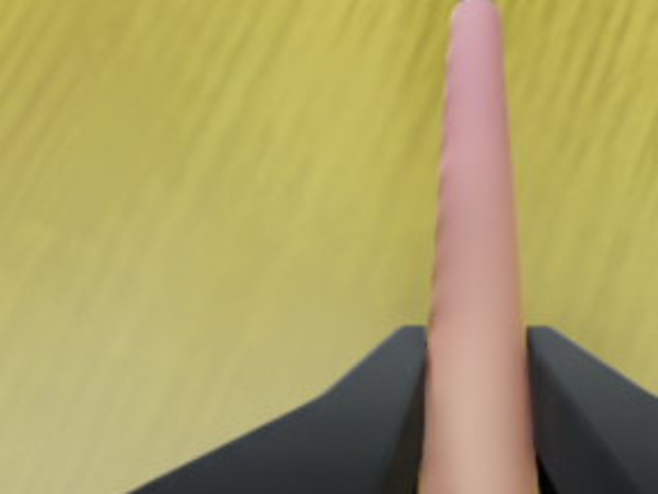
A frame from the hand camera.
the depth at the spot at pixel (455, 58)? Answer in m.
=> Maybe 0.138 meters.
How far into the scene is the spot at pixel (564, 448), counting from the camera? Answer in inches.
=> It's roughly 3.8 inches from the lens.
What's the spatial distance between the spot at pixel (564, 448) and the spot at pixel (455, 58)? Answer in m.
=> approx 0.055 meters
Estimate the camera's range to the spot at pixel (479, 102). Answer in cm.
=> Estimated at 13.4 centimeters.
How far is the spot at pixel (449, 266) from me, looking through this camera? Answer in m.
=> About 0.123 meters.
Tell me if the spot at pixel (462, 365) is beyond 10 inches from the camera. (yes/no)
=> no
